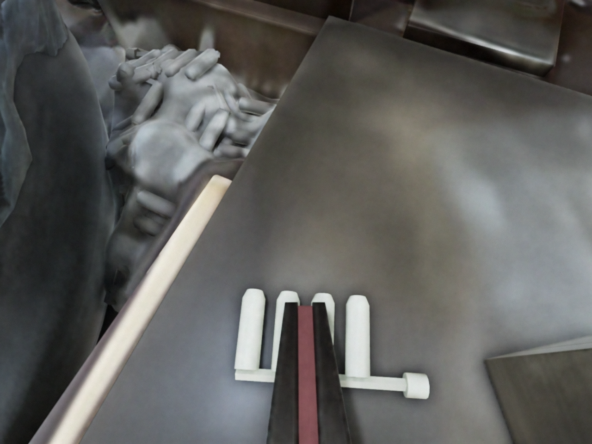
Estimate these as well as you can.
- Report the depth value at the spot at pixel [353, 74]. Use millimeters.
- 192 mm
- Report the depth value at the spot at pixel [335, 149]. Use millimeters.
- 176 mm
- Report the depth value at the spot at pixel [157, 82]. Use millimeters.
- 218 mm
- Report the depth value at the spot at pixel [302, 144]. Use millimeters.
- 177 mm
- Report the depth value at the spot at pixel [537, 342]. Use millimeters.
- 143 mm
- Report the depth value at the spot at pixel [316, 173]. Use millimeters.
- 171 mm
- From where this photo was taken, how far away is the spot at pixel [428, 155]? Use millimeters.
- 174 mm
